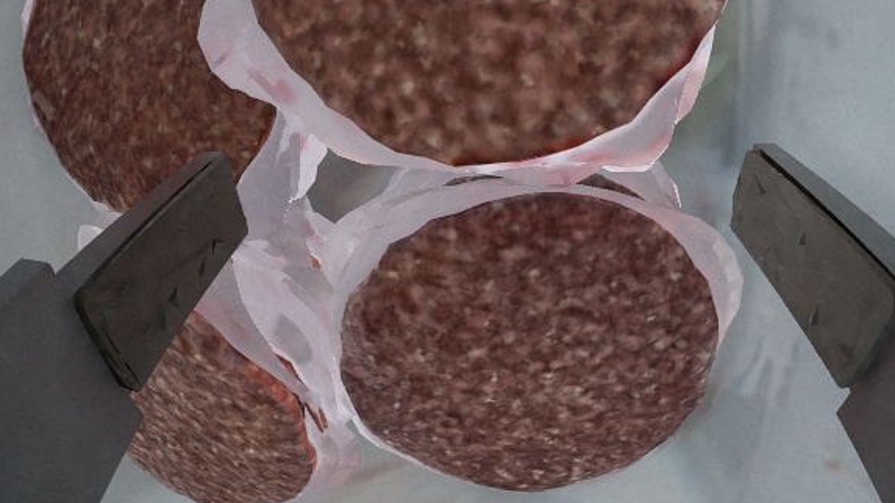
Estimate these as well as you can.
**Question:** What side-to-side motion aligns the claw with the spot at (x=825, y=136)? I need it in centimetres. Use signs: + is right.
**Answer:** 9.3

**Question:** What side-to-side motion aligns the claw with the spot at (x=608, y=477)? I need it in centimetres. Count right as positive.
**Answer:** 5.2

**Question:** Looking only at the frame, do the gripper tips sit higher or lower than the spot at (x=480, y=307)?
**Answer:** higher

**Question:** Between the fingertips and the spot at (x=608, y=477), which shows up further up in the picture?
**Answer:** the fingertips

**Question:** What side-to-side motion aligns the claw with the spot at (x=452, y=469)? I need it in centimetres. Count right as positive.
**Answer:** -1.5

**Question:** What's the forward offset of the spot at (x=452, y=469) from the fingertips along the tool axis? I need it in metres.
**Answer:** 0.025

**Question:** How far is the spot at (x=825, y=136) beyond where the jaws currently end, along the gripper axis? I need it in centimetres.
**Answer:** 3.6

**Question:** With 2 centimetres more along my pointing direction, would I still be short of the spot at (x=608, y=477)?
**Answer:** yes

